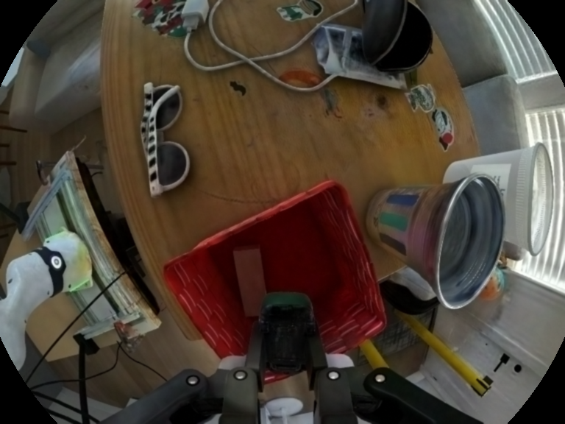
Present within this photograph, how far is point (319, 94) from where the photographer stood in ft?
0.65

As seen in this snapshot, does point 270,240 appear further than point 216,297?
Yes

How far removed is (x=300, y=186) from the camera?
0.683 feet

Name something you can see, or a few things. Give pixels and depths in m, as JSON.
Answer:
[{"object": "white charger cable", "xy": [335, 74], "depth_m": 0.178}, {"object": "wooden block", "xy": [247, 280], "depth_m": 0.196}, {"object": "sunglasses", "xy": [162, 117], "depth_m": 0.181}, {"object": "white phone charger", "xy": [193, 16], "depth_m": 0.150}, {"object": "metal cup", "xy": [442, 224], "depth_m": 0.096}, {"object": "black spectacle case", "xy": [396, 33], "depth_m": 0.121}]

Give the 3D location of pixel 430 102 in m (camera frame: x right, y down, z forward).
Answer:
(0.199, -0.147, 0.211)

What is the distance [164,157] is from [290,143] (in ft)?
0.41

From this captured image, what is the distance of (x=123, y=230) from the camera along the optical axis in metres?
0.57

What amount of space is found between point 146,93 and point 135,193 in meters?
0.11

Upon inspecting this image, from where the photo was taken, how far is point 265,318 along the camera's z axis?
0.299 ft

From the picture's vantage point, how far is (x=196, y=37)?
0.564ft

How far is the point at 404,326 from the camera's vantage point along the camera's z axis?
4.581 ft

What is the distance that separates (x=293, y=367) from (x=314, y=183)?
6.41 inches

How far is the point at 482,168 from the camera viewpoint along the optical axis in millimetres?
156

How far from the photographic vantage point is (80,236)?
0.39 meters

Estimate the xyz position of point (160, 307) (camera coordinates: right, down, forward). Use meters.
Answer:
(-0.442, 0.346, 0.631)

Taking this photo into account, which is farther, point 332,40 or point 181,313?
point 181,313

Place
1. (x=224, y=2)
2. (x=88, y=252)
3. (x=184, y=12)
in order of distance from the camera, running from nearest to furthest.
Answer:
(x=184, y=12)
(x=224, y=2)
(x=88, y=252)

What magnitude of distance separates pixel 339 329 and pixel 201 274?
0.13 m
